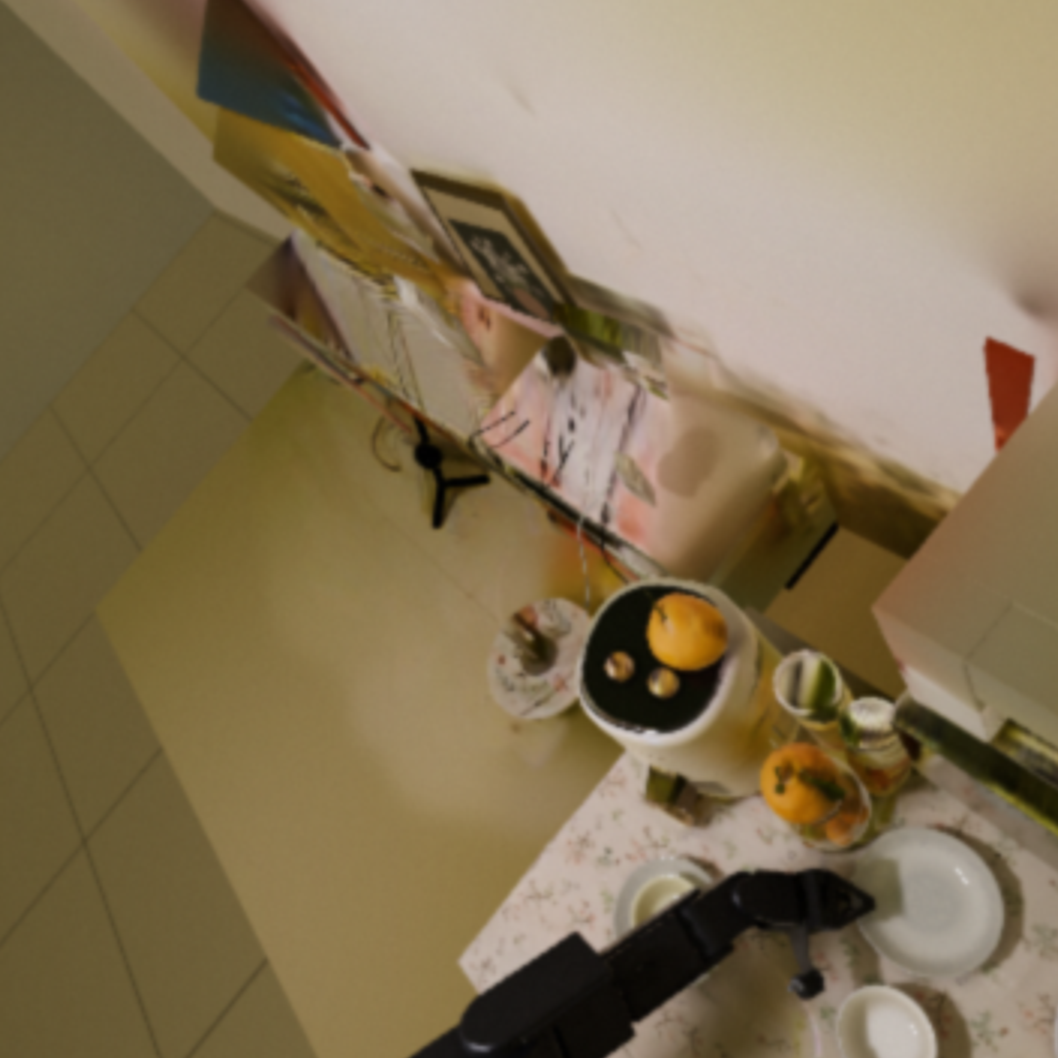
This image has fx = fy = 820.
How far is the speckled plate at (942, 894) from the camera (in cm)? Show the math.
Physical size ≈ 16.9 cm
Edges: (878, 952), (976, 854)
Apparent size = √((976 − 878)² + (952 − 854)²) = 139 px
Depth = focal length × physical size ÷ apparent size = 820 × 16.9 ÷ 139 = 99.7 cm
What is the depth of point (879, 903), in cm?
103.3
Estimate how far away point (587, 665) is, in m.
1.083
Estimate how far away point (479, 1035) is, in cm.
83.4
